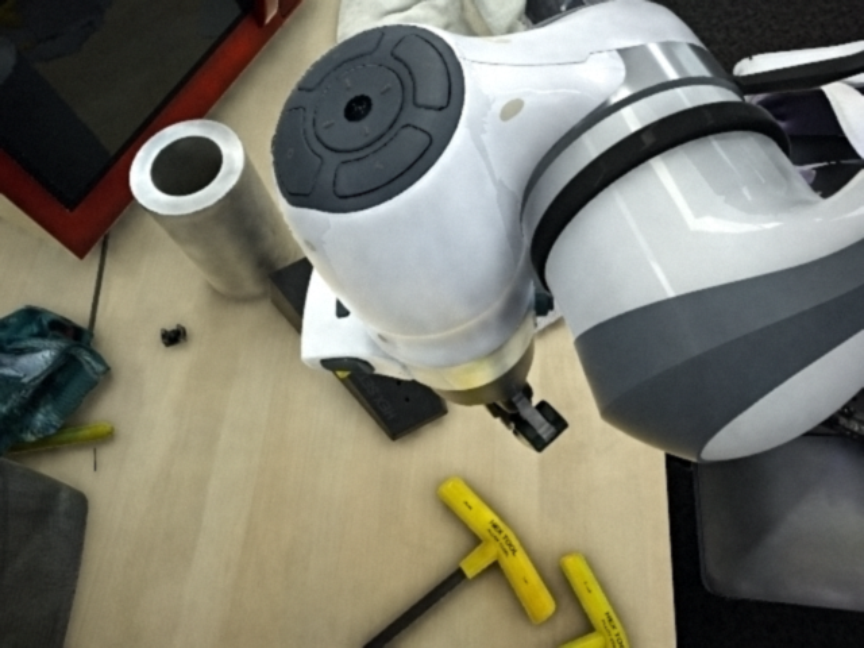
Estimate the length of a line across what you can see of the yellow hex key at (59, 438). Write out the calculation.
Real size ≈ 9.8 cm
Endpoints: (11, 446), (114, 429)
Size in the image = √((114 - 11)² + (446 - 429)²) = 104 px
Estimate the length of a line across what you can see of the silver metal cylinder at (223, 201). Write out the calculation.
Real size ≈ 9.7 cm
Endpoints: (176, 244), (257, 172)
Size in the image = √((257 - 176)² + (244 - 172)²) = 108 px
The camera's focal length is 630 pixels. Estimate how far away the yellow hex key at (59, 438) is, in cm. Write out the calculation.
Distance from the camera = focal length × real size / size in the image = 630 × 9.8 / 104 = 59.4 cm
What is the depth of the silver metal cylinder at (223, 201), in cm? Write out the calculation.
Distance from the camera = focal length × real size / size in the image = 630 × 9.7 / 108 = 56.6 cm
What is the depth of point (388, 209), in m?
0.19
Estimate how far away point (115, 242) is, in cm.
70.2
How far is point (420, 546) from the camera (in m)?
0.54
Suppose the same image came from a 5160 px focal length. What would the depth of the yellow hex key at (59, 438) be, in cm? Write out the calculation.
Distance from the camera = focal length × real size / size in the image = 5160 × 9.8 / 104 = 486.2 cm
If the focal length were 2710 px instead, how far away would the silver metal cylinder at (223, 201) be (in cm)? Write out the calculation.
Distance from the camera = focal length × real size / size in the image = 2710 × 9.7 / 108 = 243.4 cm
